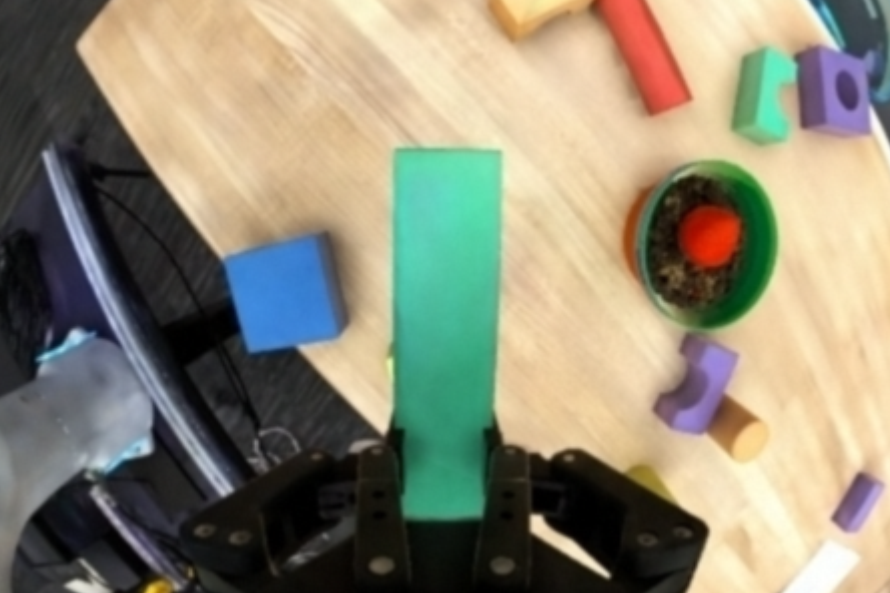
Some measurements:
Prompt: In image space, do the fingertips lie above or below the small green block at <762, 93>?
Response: below

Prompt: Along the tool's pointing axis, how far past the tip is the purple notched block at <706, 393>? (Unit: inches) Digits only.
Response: 5.0

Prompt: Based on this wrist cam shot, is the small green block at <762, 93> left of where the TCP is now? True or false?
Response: false

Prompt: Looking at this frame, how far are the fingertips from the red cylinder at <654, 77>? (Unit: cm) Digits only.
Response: 27.6

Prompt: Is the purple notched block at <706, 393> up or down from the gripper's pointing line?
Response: down

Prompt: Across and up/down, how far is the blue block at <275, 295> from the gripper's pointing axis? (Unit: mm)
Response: left by 120, up by 30

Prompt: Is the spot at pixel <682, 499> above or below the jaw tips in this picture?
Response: below

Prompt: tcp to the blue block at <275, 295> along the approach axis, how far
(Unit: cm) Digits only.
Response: 12.8

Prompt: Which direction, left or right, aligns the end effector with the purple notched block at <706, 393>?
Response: right

